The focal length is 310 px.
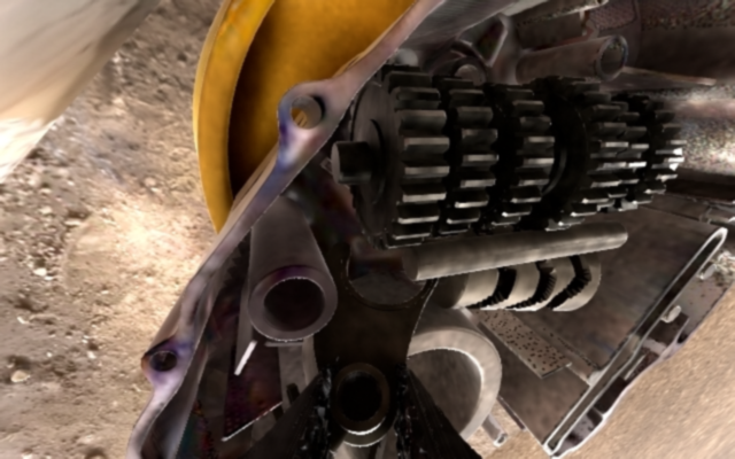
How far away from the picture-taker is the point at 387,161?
0.257 feet

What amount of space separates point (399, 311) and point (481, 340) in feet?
0.136

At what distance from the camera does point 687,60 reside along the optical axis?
105 mm

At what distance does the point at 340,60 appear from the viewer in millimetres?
148

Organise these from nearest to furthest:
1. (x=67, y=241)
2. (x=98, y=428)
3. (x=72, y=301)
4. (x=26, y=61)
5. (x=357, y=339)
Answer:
(x=357, y=339), (x=26, y=61), (x=67, y=241), (x=72, y=301), (x=98, y=428)

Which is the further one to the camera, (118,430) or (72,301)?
(118,430)

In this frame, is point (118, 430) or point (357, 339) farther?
point (118, 430)

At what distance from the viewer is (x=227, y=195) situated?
137mm

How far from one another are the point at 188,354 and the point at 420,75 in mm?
81

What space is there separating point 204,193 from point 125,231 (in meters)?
0.324

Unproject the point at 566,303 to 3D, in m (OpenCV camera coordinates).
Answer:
(0.079, 0.029, 0.122)

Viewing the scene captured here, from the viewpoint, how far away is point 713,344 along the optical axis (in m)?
0.831

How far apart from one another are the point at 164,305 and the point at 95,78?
28.1cm

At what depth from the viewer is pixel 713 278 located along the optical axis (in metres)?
0.138

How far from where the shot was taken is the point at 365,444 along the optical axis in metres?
0.081

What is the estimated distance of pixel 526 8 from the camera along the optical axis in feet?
0.374

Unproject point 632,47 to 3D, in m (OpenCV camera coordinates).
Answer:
(0.102, -0.070, 0.119)
